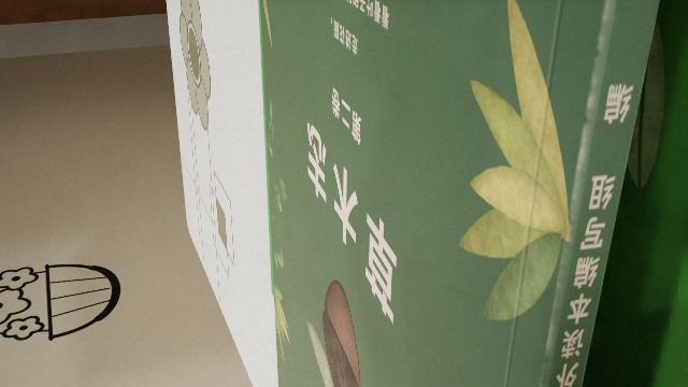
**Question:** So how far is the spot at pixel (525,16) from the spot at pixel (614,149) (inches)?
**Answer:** 0.7 in

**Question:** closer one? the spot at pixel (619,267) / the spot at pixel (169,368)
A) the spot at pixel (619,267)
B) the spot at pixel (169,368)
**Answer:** A)

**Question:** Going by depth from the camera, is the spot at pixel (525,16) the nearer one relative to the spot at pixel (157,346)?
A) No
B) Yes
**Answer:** B)

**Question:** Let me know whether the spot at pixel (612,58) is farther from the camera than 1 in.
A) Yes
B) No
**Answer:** A)

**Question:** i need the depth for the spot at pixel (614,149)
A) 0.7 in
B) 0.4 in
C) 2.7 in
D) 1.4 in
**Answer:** C)

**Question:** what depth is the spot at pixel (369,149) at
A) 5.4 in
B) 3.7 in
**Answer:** A)

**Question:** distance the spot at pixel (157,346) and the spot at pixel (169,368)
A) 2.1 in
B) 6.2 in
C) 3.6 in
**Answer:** C)

